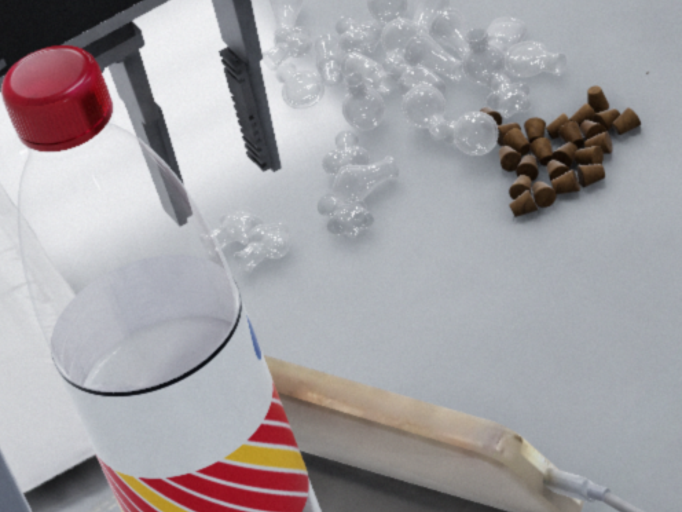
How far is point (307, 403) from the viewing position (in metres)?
0.862

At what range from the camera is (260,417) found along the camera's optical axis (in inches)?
32.70

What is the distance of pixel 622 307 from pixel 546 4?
208 mm

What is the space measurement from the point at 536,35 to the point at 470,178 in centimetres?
9.6

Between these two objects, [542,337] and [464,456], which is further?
[542,337]

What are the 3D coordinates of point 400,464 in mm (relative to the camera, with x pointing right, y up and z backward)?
(21, -72, -881)

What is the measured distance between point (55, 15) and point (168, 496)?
0.161 m

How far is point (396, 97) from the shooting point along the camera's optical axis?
1098 mm

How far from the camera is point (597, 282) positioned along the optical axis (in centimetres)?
97.4

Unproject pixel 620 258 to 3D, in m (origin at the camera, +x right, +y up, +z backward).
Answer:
(0.108, -0.001, -0.982)

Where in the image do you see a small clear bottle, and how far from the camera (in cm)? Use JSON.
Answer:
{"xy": [431, 99], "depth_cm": 106.3}

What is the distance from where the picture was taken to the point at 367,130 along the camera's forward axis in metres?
1.085

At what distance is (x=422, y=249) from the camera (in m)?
1.016

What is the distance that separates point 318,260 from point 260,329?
1.67 inches

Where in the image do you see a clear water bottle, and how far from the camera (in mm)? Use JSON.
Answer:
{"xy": [135, 395], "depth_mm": 800}

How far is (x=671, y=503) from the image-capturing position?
2.883 feet

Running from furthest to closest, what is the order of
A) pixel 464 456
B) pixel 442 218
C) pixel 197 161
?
pixel 197 161 > pixel 442 218 > pixel 464 456

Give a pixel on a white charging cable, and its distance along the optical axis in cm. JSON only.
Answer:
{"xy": [582, 486], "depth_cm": 83.5}

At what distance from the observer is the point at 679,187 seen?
3.295 ft

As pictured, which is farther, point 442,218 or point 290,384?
point 442,218
